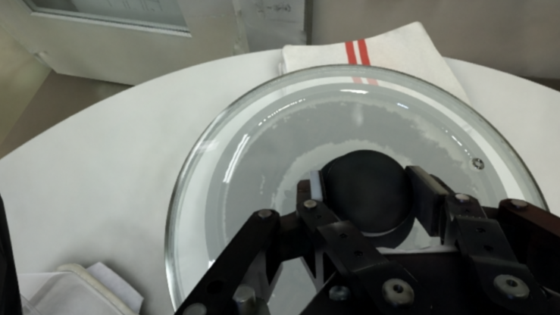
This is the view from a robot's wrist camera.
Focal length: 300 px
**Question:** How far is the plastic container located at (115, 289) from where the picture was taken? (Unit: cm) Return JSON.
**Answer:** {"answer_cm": 23.7}

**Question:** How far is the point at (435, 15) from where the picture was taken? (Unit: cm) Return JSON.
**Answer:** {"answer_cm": 95.1}

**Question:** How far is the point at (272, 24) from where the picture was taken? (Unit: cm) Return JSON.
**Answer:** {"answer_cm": 107.2}

